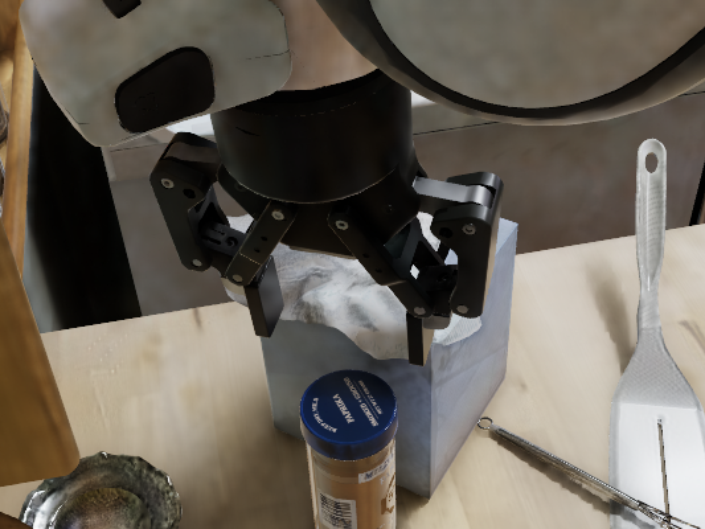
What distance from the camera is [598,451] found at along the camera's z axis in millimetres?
617

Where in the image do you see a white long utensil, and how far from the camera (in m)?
[668, 392], 0.641 m

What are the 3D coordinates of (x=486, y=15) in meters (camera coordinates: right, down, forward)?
(0.023, -0.043, 0.174)

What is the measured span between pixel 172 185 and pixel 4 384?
10.6 centimetres

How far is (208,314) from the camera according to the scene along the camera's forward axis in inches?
28.28

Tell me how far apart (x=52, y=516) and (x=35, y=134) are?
1.815 feet

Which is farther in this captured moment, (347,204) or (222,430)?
(222,430)

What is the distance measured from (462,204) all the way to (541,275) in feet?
1.212

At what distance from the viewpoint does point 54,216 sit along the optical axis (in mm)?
1077

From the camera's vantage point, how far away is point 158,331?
0.707m

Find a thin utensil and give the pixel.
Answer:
(643, 507)

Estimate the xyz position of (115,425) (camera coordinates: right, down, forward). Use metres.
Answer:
(-0.151, 0.103, 0.646)

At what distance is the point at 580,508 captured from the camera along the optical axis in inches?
23.13

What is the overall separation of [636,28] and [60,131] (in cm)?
112.5

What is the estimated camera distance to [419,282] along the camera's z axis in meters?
0.425

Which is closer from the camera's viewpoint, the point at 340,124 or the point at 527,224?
the point at 340,124

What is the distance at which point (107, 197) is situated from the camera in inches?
65.13

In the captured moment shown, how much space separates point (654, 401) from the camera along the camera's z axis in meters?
0.640

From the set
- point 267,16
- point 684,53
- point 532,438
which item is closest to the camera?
point 684,53
